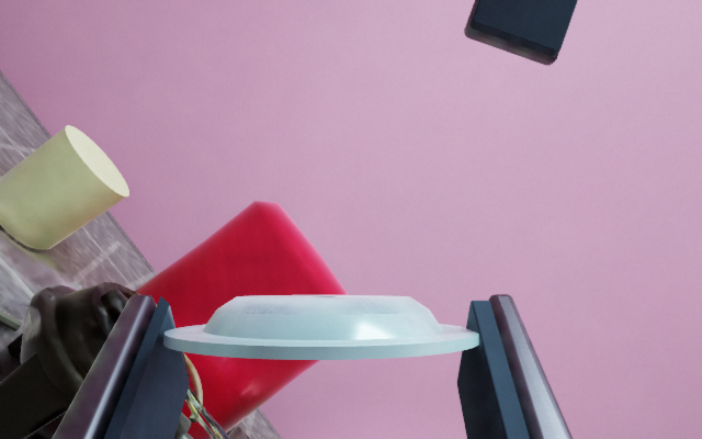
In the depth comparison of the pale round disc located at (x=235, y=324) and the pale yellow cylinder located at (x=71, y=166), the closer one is the pale round disc.
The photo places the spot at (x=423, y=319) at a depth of 84 millimetres.
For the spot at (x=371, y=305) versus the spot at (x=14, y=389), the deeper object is the spot at (x=14, y=389).
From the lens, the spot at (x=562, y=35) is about 131 millimetres away.
